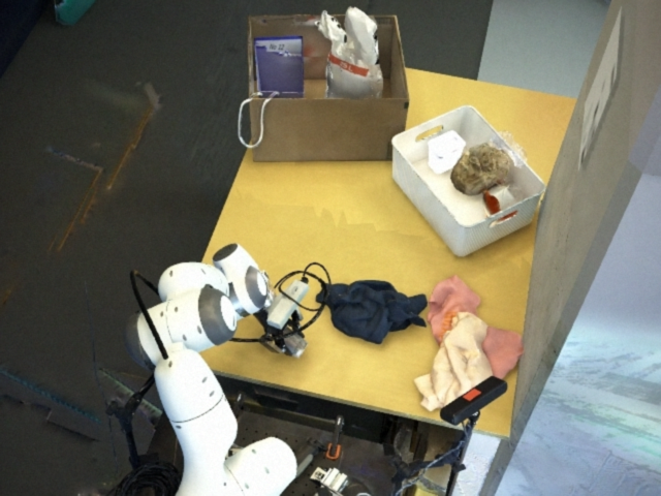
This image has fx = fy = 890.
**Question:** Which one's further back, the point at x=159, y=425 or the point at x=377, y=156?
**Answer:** Looks like the point at x=377, y=156.

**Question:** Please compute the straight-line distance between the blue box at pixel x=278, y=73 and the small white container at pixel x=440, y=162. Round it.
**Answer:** Somewhere around 0.6 m.

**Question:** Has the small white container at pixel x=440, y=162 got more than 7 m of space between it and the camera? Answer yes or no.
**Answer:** no

